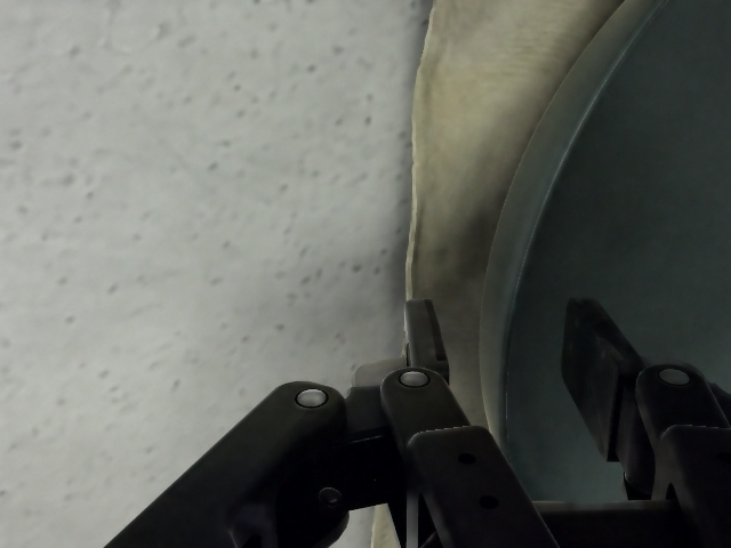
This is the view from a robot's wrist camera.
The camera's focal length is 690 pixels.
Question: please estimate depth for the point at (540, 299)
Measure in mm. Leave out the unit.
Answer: 201

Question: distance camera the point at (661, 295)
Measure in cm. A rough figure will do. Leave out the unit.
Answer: 22

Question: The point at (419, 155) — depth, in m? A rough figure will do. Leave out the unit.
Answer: 0.18

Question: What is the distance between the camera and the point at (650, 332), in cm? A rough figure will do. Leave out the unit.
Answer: 22

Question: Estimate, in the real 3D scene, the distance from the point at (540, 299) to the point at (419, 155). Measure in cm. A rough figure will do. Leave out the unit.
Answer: 6

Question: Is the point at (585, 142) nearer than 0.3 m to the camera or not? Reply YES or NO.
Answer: YES

